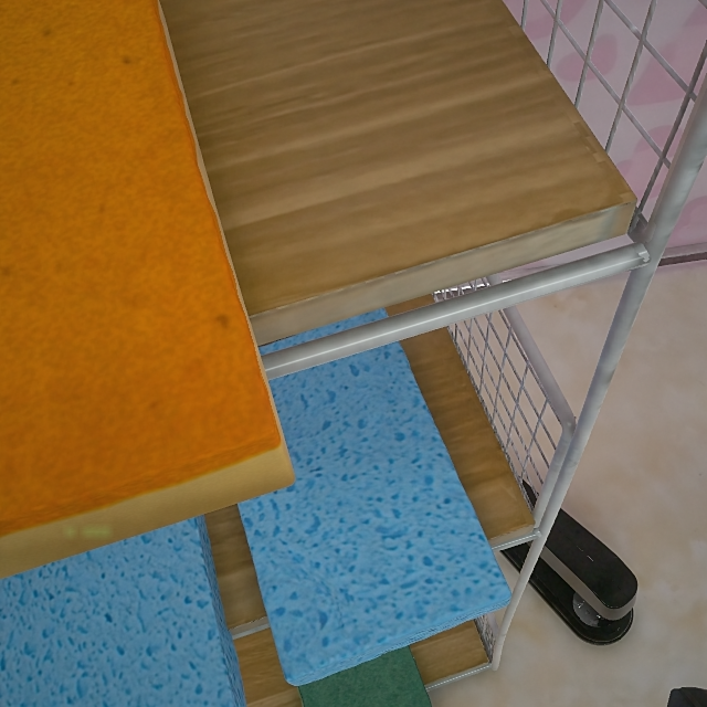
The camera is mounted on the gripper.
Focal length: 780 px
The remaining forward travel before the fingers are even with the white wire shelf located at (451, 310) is 0.062 m.
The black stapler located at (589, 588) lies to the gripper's right.
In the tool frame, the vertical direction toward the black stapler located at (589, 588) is down.
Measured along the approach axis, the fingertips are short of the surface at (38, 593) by 0.138 m.
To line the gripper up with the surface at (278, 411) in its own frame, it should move 0.018 m left and 0.066 m down.
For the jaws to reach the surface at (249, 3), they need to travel 0.015 m left, 0.073 m up and 0.122 m forward.
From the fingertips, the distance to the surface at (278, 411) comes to 0.197 m.
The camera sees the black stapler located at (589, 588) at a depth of 0.441 m.
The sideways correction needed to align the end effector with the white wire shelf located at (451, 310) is 0.022 m right.
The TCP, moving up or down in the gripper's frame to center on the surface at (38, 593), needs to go 0.107 m down.
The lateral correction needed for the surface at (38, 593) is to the left.
